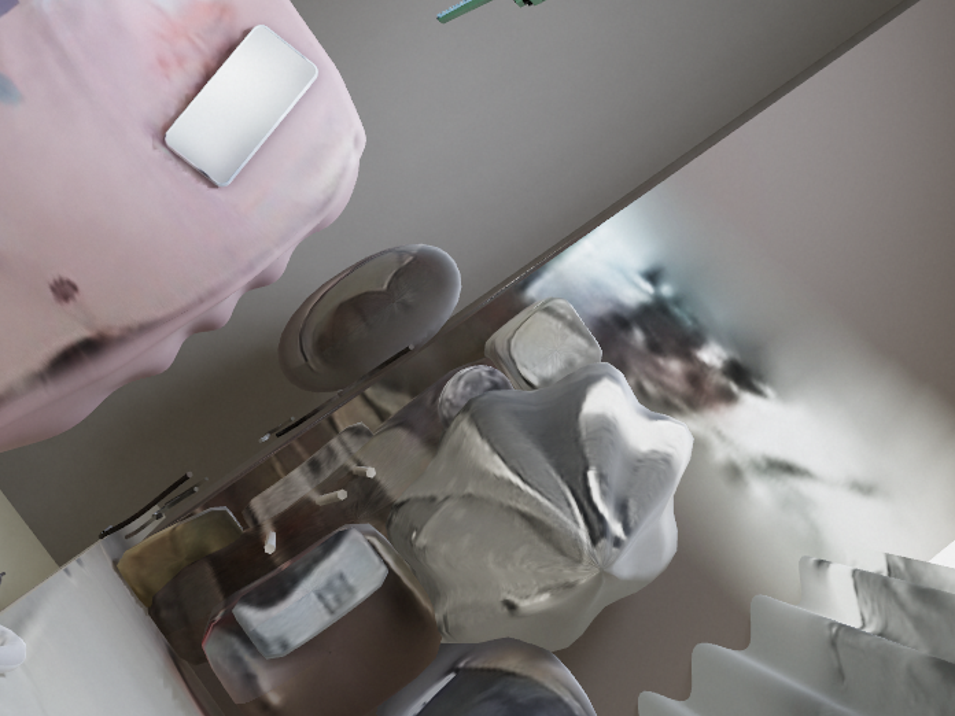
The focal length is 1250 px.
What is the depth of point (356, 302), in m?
1.205
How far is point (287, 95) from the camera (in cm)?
125.1
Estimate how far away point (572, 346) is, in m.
1.147
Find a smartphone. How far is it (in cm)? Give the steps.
Position in the image: (244, 76)
Edge pixels: (191, 165), (290, 45)
Apparent size = sqrt((290 - 191)^2 + (165 - 45)^2) = 156 px
True size: about 15.7 cm
Distance from the camera = focal length * true size / apparent size = 1250 * 15.7 / 156 = 125.8 cm
